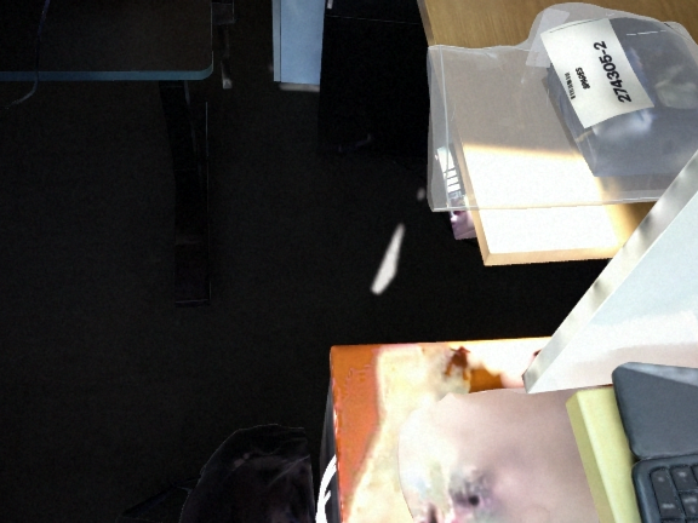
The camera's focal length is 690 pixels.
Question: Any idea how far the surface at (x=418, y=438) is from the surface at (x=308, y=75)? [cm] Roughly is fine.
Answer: 129

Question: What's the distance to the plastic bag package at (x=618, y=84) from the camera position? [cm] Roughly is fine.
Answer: 73

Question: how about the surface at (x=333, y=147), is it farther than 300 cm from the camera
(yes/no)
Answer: no

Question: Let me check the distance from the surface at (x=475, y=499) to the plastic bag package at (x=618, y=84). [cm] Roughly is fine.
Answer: 50

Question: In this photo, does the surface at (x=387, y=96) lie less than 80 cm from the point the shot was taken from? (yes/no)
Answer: no

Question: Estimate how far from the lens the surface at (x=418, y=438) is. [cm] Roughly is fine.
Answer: 85

